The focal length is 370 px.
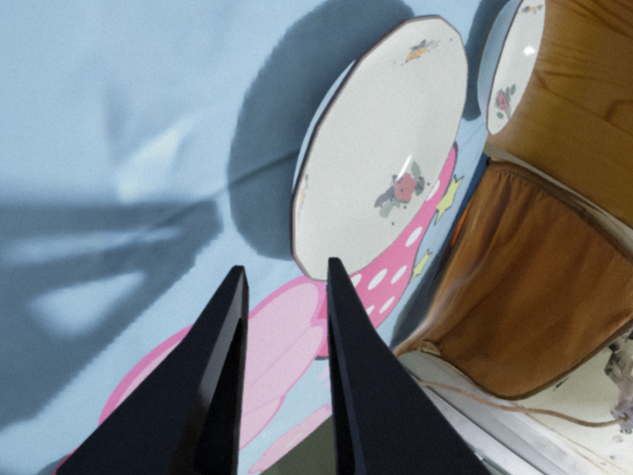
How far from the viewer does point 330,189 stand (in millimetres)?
144

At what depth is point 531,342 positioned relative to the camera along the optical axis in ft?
1.502

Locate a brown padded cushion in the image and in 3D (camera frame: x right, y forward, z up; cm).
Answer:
(524, 304), at (28.8, 45.1, -9.7)

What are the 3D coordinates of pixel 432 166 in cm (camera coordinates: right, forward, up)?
(6.0, 18.3, 3.6)

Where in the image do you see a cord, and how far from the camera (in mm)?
[509, 408], 371 mm

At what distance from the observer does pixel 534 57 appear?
0.779 ft

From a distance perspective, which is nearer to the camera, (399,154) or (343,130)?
(343,130)

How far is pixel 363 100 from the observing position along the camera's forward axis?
0.418 feet

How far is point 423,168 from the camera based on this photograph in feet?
0.598

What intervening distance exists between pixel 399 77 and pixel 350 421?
0.411 feet

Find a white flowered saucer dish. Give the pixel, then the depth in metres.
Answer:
(364,140), 0.143 metres

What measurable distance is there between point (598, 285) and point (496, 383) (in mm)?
286

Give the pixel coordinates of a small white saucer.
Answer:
(502,48)

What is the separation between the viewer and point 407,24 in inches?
3.73

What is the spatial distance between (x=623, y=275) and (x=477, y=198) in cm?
21.2

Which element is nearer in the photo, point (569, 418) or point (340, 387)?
point (340, 387)

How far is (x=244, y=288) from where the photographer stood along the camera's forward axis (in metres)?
0.107

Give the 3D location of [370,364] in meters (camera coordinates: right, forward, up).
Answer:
(0.010, 0.065, -0.024)

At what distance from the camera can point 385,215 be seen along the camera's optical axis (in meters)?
0.182

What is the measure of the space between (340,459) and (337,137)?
104 millimetres

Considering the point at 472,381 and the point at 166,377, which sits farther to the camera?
the point at 472,381
